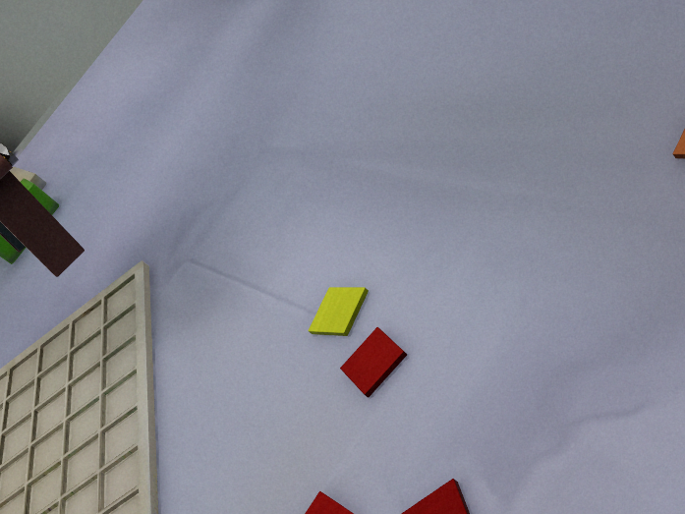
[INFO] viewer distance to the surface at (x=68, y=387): 0.627 meters
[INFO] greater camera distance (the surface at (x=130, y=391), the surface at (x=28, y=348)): The surface at (x=28, y=348)
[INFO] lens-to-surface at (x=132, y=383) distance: 0.589 meters
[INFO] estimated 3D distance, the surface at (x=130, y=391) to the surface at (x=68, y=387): 0.062 meters
